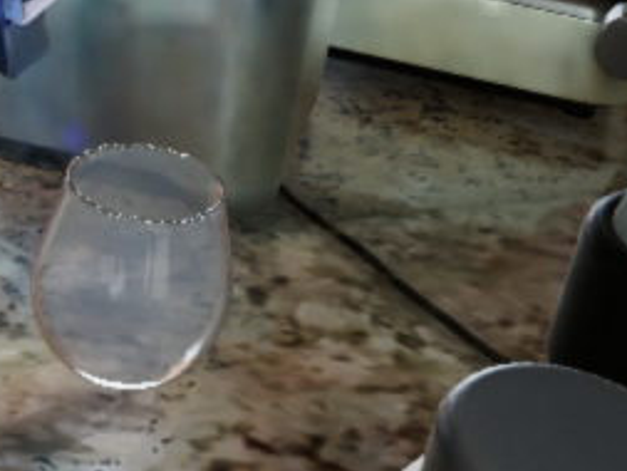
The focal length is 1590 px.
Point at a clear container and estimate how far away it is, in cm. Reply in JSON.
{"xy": [117, 291], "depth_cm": 63.9}
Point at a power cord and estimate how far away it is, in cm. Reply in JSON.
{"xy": [345, 239], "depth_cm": 81.5}
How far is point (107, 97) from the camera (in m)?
0.787
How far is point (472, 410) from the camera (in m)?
0.339
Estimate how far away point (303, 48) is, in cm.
78.1
